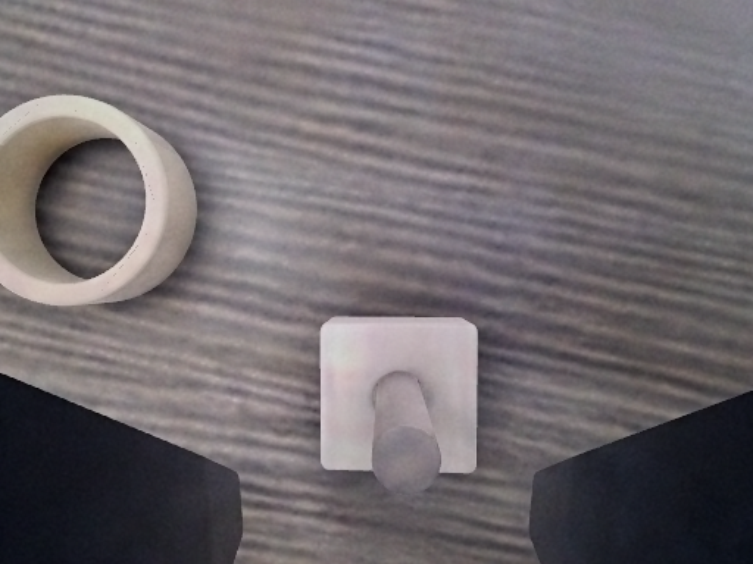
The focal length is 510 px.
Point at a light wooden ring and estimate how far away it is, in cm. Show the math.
Location: (21, 256)
Edges: (98, 99), (98, 304)
Size in the image = 304 − 99 = 205 px
Actual size ≈ 3.9 cm
Distance = focal length × actual size ÷ size in the image = 510 × 3.9 ÷ 205 = 9.7 cm
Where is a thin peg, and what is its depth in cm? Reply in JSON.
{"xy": [414, 464], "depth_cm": 6.3}
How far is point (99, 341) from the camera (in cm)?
11.4
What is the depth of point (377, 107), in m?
0.11
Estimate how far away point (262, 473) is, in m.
0.11
